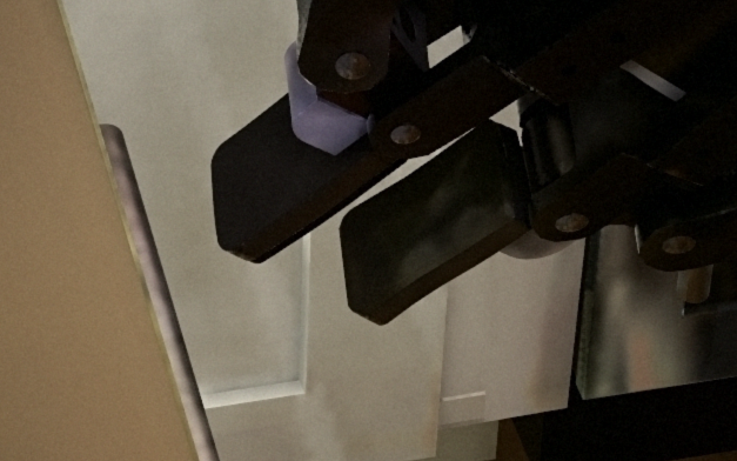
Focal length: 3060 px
Could you estimate how much farther the surface at (167, 226) is from the camera than the surface at (694, 109)? Answer in m. Leave out the unit.
0.85

Tell me the distance from the viewpoint to the surface at (248, 411). Answer in m. Leave out the unit.
1.39

I need to know which is nearer the camera, the surface at (404, 49) or the surface at (182, 151).
surface at (404, 49)

Quick one: depth of the surface at (430, 369)? Answer in m. Leave out the unit.
1.40

Looking at this photo, what's the depth of the surface at (188, 339)? Answer in m. Leave out the unit.
1.36

